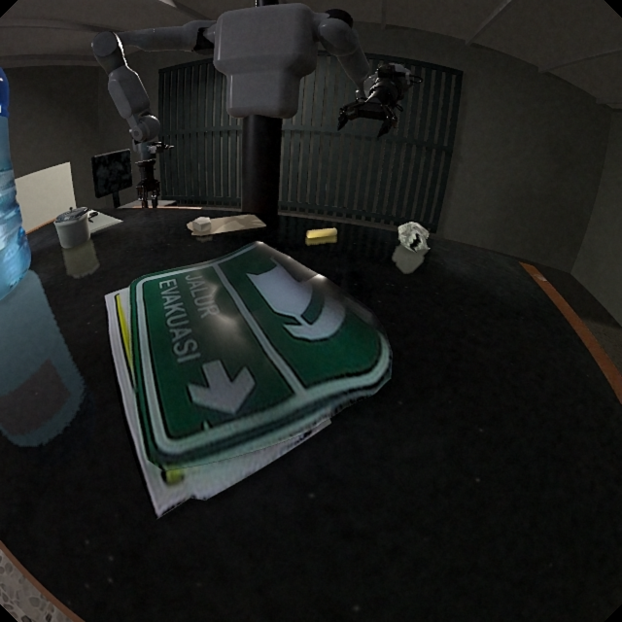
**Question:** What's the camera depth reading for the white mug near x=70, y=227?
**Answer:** 435 mm

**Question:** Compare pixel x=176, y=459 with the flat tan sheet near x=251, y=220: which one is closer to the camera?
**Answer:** pixel x=176, y=459

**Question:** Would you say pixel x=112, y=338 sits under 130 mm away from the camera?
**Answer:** no

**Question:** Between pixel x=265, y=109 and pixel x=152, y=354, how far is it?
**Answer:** 791 mm

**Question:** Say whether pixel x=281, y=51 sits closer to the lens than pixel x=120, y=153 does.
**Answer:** yes

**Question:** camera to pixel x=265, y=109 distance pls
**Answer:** 718 mm

